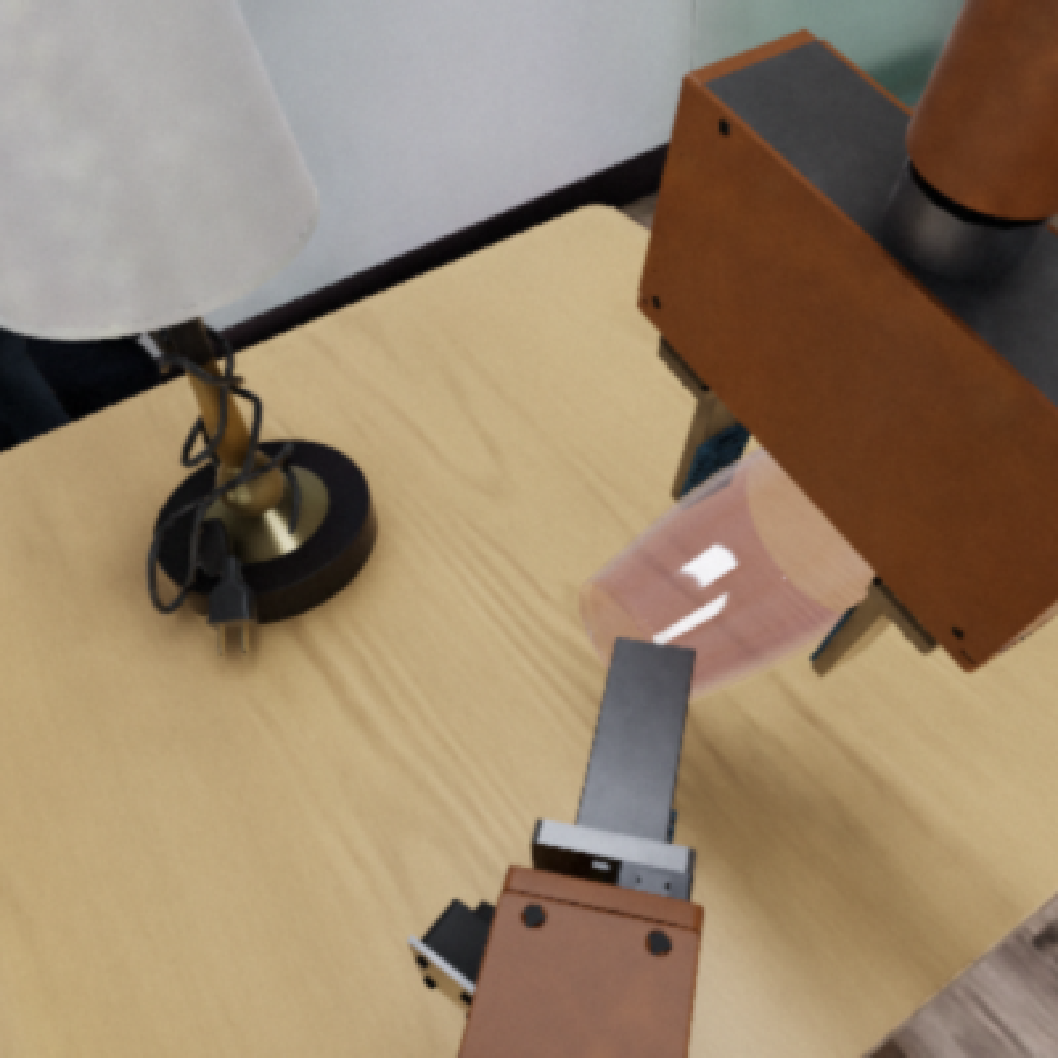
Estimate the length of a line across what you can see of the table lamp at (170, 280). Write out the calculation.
True span ≈ 12.8 cm
Opposite edges: (27, 335), (317, 225)
Span in the image = sqrt((317 - 27)^2 + (335 - 225)^2) = 310 px
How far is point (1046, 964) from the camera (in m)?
1.065
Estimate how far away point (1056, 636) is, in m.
0.498
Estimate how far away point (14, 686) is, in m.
0.542
